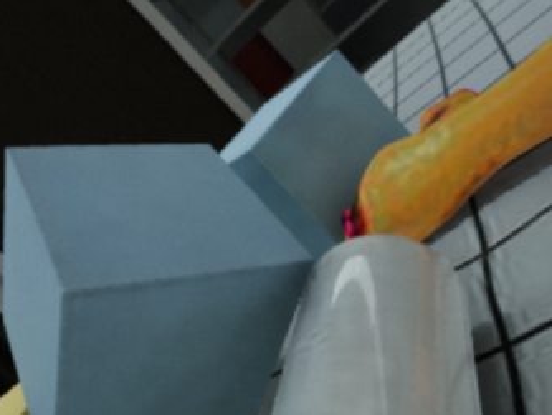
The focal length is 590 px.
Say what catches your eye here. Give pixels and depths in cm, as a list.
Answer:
- blue foam cube (106, 293): 13.4 cm

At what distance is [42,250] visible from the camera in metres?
0.142

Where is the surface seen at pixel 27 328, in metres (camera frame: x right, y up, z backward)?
(-0.073, -0.035, -0.168)

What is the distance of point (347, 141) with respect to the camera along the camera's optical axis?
0.270 m

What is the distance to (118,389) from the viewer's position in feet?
0.506

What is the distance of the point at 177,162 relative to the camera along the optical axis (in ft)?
0.639

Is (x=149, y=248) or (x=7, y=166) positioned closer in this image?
(x=149, y=248)

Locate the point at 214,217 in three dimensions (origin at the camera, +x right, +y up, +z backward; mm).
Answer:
(-18, -3, -171)

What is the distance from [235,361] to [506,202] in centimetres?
11.1

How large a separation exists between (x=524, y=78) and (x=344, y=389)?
136mm

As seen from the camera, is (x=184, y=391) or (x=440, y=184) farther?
(x=440, y=184)

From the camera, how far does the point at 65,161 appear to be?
0.580 ft

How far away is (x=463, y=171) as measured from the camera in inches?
8.65

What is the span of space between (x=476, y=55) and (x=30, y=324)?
0.313m

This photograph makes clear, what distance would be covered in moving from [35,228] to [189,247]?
0.039 m

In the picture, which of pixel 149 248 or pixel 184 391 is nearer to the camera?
pixel 149 248

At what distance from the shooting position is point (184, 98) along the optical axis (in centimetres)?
101.0

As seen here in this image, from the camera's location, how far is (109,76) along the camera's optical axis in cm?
92.4
